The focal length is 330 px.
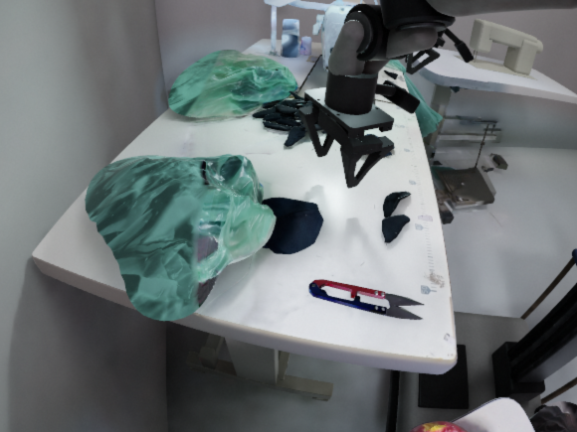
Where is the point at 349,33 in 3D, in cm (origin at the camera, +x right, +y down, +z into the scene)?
(5.5, -16.6, 25.9)

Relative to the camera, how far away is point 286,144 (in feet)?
1.73

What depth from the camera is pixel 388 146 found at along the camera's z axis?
0.36 meters

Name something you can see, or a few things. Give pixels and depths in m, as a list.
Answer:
- green plastic bag (189,199): 0.315 m

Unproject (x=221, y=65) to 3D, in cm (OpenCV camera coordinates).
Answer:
(-15.0, -33.8, 66.5)

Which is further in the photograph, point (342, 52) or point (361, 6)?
point (342, 52)

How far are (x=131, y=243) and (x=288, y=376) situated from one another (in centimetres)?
76.9

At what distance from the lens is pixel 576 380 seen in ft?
1.94

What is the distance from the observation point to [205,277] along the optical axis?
0.25 metres

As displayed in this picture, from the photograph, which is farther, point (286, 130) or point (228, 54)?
point (228, 54)

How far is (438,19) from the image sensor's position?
0.20 metres

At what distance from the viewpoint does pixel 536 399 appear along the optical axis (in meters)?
0.64

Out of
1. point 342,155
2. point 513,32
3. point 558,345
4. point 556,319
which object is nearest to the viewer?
point 342,155

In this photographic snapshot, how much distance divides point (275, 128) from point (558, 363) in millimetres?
849

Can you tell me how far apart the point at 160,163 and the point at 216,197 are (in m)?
0.10

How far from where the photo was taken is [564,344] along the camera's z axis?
485 millimetres

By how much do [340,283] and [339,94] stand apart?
7.89 inches

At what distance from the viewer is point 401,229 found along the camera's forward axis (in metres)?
0.39
